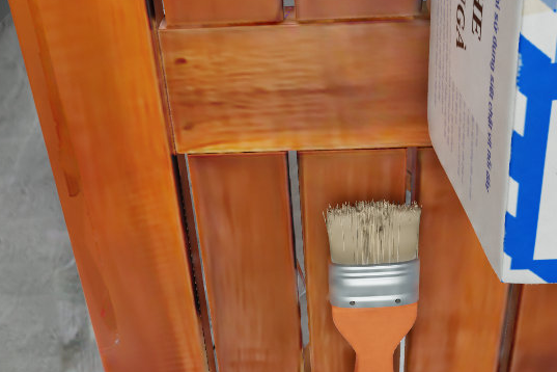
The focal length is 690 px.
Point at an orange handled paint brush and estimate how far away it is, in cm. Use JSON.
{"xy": [374, 328], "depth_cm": 28.2}
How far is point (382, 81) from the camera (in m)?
0.236
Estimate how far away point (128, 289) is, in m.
0.289
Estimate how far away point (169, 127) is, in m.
0.248
